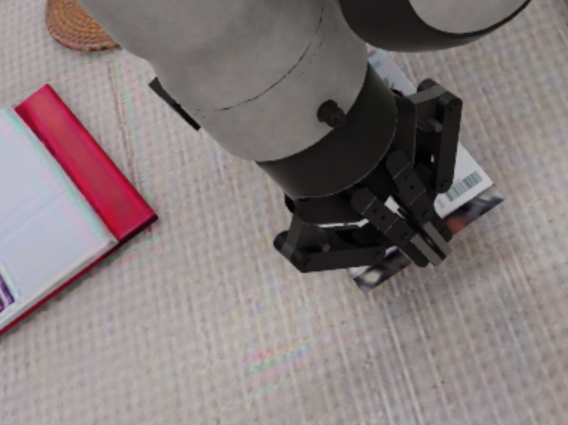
### The spot at (47, 151) — depth (cm)?
107.9

### In this picture, how far from the camera is the spot at (265, 159) (cm)?
67.5

### how far the spot at (558, 194) from the spot at (265, 159)
Measure in cm.
25.6

### Distance of the spot at (521, 408) from the lens (cm)?
77.6

### How far away does the spot at (558, 194) sit from the point where this was shot (cm)?
86.4

### The spot at (442, 46) — depth (cm)?
55.8

### Looking at this photo, is the spot at (241, 97) or the spot at (424, 216) farther from where the picture was taken?
spot at (424, 216)

